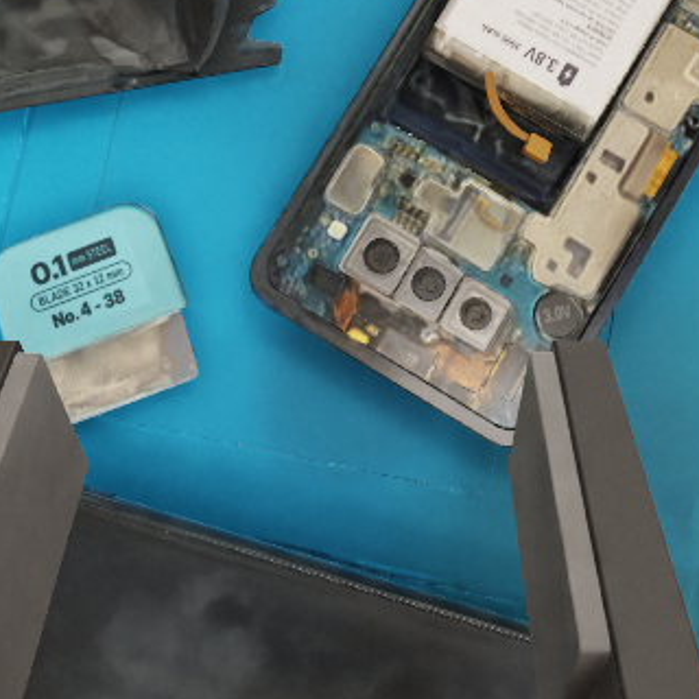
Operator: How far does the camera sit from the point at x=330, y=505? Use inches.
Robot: It's roughly 7.5 in from the lens.
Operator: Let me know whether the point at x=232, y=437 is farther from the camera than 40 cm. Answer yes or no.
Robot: No
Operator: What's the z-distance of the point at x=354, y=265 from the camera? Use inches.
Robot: Depth: 7.0 in.
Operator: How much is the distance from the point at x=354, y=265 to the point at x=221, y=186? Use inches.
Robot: I get 1.4 in.
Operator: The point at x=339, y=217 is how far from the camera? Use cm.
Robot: Approximately 18.0 cm.
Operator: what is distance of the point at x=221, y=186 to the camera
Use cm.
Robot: 18.7 cm, roughly.
